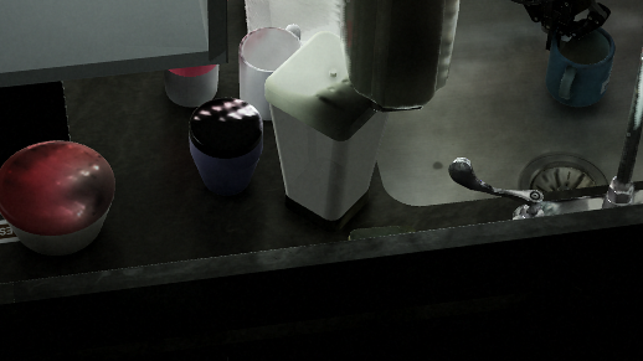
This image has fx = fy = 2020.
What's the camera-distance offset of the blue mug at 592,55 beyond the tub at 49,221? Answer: 0.45 m.
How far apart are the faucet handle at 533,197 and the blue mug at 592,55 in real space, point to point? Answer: 0.45 m.
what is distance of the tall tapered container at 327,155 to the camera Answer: 2.24 m.
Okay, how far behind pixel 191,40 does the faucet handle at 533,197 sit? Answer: 0.43 m.
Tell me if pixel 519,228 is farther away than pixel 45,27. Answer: Yep.
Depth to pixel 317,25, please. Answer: 2.58 m.
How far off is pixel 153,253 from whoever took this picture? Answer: 2.34 m.
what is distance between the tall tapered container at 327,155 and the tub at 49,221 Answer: 0.32 m.
